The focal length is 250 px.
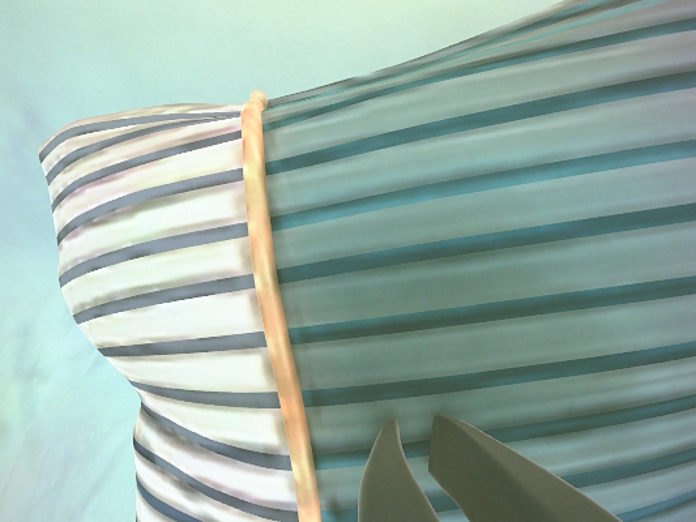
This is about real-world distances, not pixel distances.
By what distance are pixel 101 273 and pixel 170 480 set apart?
0.12 metres

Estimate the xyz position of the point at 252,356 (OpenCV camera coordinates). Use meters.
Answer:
(-0.045, 0.044, 0.111)

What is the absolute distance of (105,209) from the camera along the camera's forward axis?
133mm

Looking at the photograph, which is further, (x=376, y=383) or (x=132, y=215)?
(x=132, y=215)

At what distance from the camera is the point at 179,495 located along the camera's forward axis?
0.425 feet

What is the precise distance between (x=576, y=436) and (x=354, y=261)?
11.9 cm

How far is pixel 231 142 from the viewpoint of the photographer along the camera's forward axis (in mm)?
122

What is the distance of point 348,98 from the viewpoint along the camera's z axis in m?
0.12

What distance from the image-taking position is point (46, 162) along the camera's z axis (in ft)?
0.51

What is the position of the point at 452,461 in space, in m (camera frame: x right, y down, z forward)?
(0.037, 0.072, 0.093)

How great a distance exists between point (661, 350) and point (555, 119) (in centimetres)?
10.2

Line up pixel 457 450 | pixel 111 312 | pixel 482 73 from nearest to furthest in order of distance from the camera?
pixel 457 450
pixel 482 73
pixel 111 312

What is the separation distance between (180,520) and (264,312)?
5.36 inches

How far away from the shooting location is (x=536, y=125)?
0.345 ft

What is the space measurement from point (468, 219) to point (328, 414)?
101 millimetres

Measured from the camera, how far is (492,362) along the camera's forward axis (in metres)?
0.11

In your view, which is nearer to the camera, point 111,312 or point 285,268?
point 285,268

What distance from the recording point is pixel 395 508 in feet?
0.19

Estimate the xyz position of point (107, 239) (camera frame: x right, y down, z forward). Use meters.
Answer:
(-0.140, -0.013, 0.132)

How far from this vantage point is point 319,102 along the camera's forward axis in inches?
4.78

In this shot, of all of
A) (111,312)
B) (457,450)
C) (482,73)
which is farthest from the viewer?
(111,312)

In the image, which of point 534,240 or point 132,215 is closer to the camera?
point 534,240

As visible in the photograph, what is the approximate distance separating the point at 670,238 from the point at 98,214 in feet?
0.90
